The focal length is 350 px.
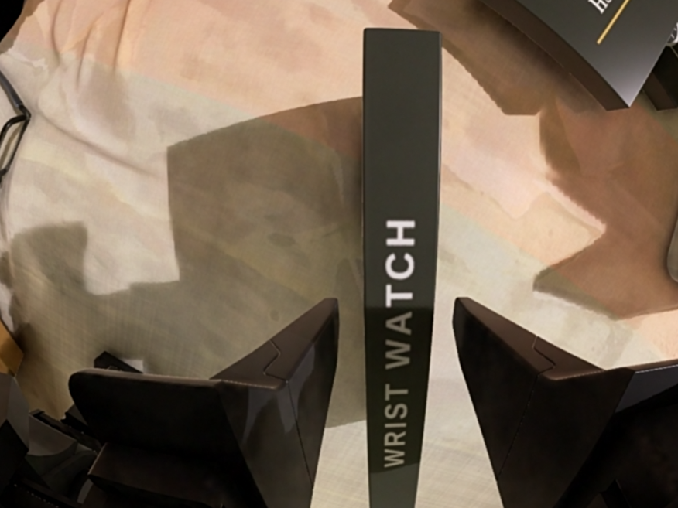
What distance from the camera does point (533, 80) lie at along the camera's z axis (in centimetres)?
16.7

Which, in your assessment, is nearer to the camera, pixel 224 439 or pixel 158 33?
pixel 224 439

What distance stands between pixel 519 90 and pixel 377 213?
0.148 metres

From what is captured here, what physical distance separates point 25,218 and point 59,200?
0.043 meters

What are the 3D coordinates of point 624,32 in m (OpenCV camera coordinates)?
(0.136, -0.121, 0.111)

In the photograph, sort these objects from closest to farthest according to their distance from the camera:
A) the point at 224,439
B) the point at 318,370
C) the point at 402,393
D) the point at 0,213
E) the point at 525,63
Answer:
the point at 224,439
the point at 318,370
the point at 402,393
the point at 525,63
the point at 0,213

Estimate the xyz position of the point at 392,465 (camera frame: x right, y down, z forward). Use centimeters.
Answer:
(1.9, 7.9, 11.4)

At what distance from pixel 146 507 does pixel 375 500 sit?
0.115m

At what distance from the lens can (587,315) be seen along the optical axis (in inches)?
7.57

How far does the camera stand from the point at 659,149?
0.157m

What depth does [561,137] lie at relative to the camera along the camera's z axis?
176 millimetres

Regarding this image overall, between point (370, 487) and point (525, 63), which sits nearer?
point (370, 487)

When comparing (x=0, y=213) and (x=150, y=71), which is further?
(x=0, y=213)

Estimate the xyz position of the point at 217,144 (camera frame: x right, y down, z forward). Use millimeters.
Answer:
(-70, -62, 186)

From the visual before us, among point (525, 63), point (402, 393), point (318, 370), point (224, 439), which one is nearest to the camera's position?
point (224, 439)

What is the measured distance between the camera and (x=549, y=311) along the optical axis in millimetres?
195

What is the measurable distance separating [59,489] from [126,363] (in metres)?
0.132

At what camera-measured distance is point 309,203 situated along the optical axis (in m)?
0.188

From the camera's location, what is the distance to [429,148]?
0.282 feet

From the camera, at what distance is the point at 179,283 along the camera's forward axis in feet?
0.693

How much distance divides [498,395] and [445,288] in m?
0.131

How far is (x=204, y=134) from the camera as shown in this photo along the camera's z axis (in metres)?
0.185

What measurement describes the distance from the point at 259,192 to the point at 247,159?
0.066 ft
